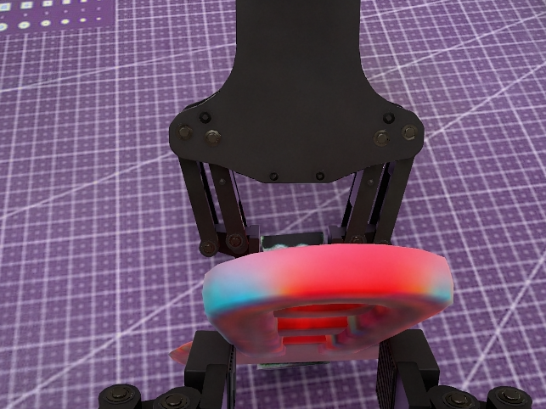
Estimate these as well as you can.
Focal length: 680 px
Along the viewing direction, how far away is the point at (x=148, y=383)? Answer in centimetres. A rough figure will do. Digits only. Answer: 26
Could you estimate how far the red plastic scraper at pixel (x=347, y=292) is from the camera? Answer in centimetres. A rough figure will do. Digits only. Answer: 8
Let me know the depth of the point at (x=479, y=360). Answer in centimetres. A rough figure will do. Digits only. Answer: 26
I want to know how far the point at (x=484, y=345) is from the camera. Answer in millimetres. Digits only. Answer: 265
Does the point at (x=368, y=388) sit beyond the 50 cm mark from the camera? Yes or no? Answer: No
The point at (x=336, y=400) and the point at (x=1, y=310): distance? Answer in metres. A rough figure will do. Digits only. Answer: 0.14
